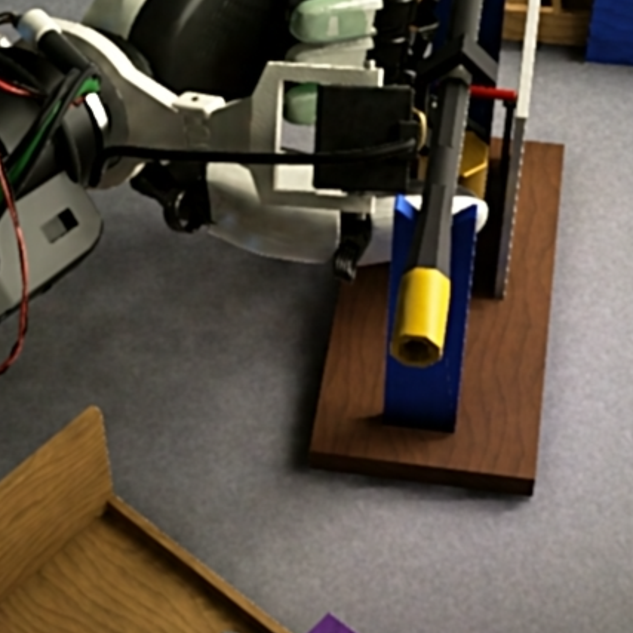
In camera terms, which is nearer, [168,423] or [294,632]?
[294,632]

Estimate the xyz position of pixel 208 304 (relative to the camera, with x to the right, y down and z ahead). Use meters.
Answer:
(-0.045, -0.005, 0.761)

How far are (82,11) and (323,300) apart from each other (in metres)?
0.217

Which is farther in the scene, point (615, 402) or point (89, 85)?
point (615, 402)

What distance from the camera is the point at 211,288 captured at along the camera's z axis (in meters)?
0.767

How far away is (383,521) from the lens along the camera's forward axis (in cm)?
69.3

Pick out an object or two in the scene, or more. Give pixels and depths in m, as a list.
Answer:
- arrow (414, 316): 0.577 m

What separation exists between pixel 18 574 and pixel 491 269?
234mm

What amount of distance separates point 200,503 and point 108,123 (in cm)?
15.9

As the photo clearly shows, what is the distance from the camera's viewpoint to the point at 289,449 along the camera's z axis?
2.342ft

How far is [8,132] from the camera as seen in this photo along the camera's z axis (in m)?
0.571

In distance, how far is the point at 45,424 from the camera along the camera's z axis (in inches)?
28.40

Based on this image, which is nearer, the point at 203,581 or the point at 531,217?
the point at 203,581

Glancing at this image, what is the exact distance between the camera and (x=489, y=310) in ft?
2.435

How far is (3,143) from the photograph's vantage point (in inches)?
22.40

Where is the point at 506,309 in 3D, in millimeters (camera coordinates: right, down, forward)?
(77, -3, 743)

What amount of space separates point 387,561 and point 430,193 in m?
0.149

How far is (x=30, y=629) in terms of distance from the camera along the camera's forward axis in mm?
652
